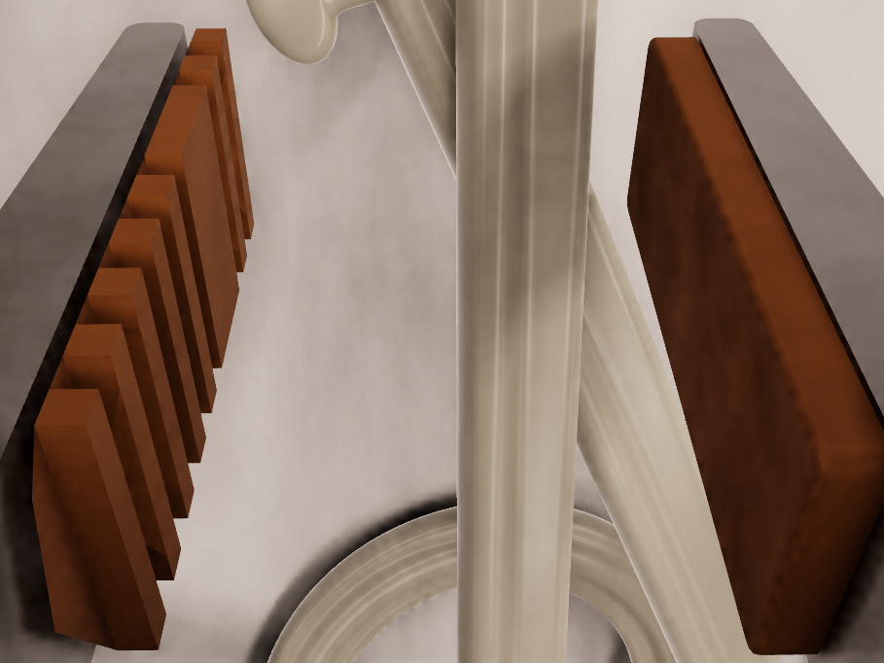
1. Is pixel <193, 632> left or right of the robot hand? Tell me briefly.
With the gripper as reference, pixel <193, 632> sits to the left.
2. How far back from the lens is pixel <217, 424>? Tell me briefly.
The camera sees pixel <217, 424> at a depth of 12cm.
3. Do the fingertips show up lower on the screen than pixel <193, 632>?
No.
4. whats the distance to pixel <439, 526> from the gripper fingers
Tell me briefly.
The straight-line distance between the gripper tips and pixel <439, 526> is 7cm.
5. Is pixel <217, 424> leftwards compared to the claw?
Yes.
